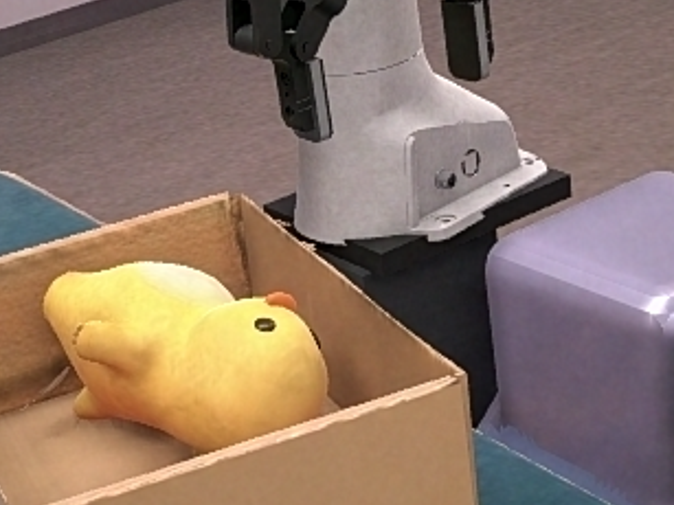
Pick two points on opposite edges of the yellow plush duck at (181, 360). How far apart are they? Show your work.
Real span ~ 10.8 cm
Opposite edges: (162, 429), (205, 274)
Span in pixels = sqrt((205 - 162)**2 + (429 - 274)**2) = 161 px
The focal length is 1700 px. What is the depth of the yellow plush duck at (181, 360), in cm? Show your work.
Distance from the camera = focal length * real span / span in pixels = 1700 * 10.8 / 161 = 114.0 cm
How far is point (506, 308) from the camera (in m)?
1.305
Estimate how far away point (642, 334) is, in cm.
118.1
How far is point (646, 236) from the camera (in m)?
1.269
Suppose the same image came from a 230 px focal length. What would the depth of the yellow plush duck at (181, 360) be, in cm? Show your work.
Distance from the camera = focal length * real span / span in pixels = 230 * 10.8 / 161 = 15.4 cm
